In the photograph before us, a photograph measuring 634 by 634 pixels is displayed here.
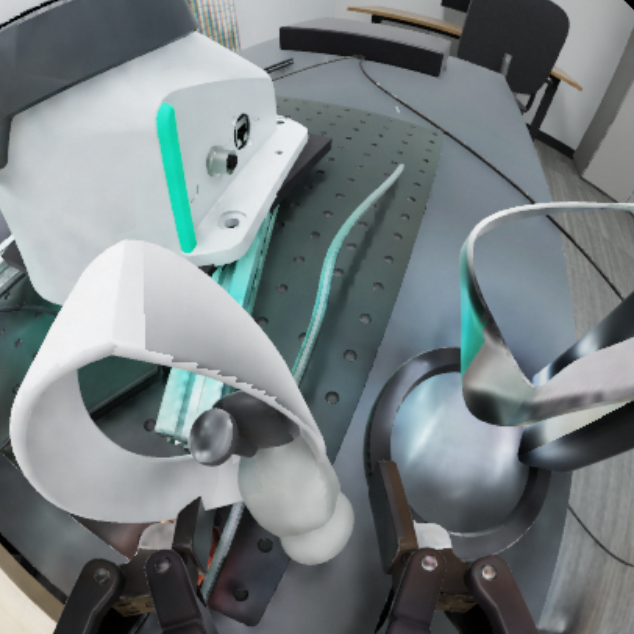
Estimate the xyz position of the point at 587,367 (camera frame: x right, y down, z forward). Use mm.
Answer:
(83, 11, 83)

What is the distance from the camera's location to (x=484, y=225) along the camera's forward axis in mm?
152

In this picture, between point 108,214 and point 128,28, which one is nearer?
point 128,28

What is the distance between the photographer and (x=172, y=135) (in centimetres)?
11.7

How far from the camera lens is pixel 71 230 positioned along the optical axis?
0.408 ft

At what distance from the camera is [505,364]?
0.121m

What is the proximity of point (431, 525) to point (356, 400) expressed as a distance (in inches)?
3.07

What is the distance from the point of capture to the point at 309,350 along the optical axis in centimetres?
13.5

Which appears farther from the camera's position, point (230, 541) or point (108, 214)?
point (108, 214)

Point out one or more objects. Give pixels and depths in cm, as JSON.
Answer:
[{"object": "white curved band", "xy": [205, 327], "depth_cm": 4.3}]

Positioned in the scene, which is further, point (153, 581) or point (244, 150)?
point (244, 150)

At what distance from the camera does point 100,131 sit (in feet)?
0.333

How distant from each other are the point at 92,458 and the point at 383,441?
0.426 ft

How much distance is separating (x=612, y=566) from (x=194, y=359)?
1.481 meters

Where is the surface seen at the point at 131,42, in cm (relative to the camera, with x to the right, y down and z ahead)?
(-6.3, -10.5, 8.8)

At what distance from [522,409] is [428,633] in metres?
0.093

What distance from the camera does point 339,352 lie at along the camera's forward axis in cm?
17.9

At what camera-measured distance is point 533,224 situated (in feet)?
0.929
